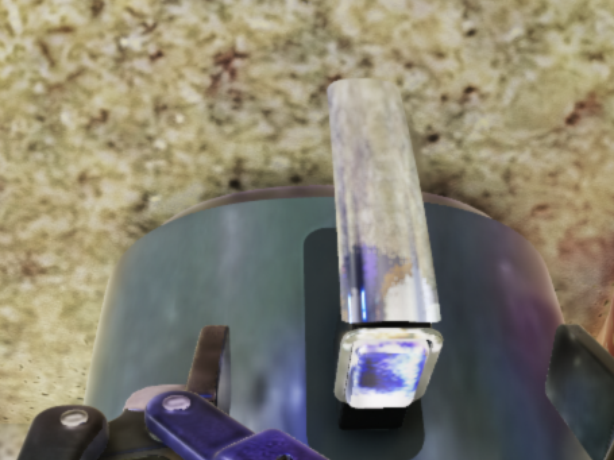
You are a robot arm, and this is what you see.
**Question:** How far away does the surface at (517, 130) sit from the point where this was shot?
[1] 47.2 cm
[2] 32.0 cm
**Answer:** [2] 32.0 cm

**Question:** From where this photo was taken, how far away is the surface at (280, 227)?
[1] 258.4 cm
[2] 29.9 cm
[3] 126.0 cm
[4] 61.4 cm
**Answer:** [2] 29.9 cm

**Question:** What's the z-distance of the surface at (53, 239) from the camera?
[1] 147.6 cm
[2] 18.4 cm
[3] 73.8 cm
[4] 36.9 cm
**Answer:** [4] 36.9 cm

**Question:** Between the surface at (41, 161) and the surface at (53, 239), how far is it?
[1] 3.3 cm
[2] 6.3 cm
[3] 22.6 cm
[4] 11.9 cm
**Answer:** [2] 6.3 cm

